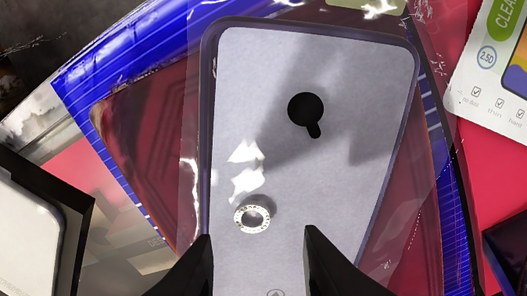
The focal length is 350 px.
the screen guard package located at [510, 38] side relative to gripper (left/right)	right
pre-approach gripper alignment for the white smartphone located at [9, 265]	19.2 cm to the left, 10.8 cm down
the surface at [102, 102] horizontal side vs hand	left
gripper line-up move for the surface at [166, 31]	4.0 cm to the left, 5.7 cm up
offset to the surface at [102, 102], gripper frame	6.3 cm to the left, 3.4 cm up, 4.2 cm forward
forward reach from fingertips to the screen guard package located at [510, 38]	5.7 cm
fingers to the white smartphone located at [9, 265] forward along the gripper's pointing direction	6.5 cm
